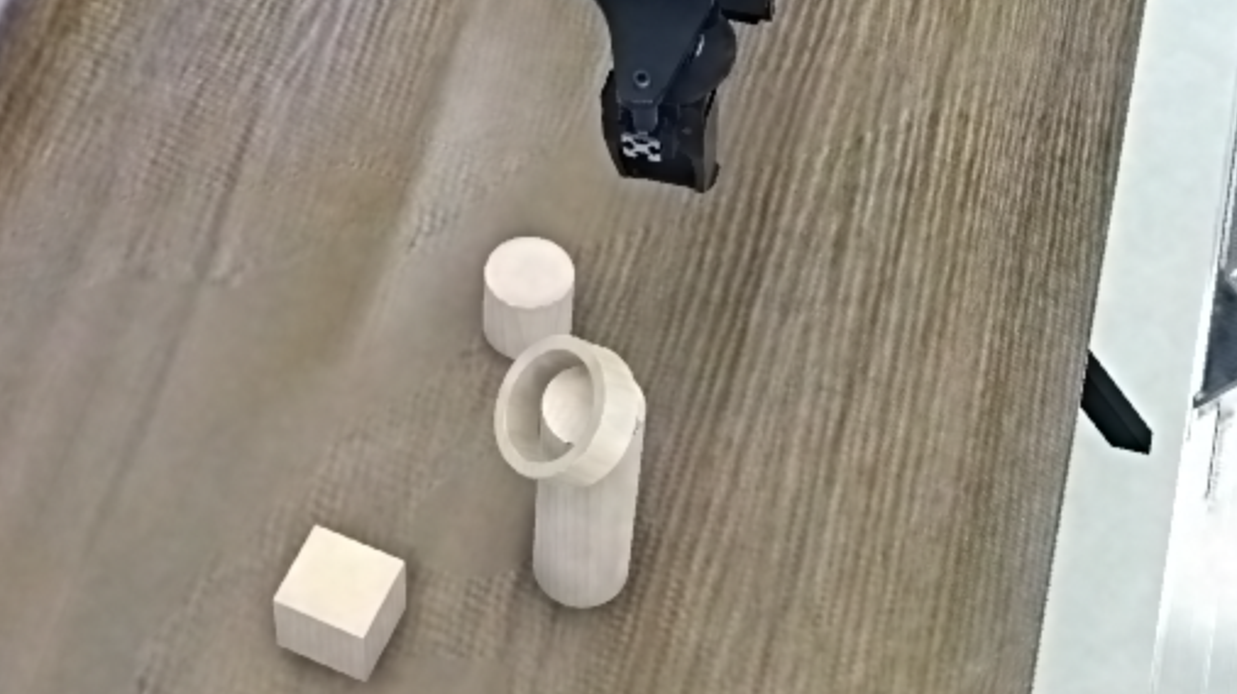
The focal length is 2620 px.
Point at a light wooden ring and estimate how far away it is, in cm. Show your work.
Position in the image: (622, 414)
Endpoints: (543, 481), (589, 342)
Size in pixels = sqrt((589 - 543)**2 + (481 - 342)**2) = 146 px
Physical size ~ 4.1 cm
Depth = focal length * physical size / size in pixels = 2620 * 4.1 / 146 = 73.6 cm
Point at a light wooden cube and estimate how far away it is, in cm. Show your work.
Position in the image: (338, 617)
Endpoints: (315, 659), (365, 545)
Size in pixels = sqrt((365 - 315)**2 + (659 - 545)**2) = 124 px
Physical size ~ 3.9 cm
Depth = focal length * physical size / size in pixels = 2620 * 3.9 / 124 = 82.4 cm
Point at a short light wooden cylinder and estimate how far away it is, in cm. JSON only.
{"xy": [524, 292], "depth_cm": 83.7}
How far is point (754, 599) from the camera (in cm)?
80.0
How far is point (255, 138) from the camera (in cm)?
92.0
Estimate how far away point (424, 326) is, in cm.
86.8
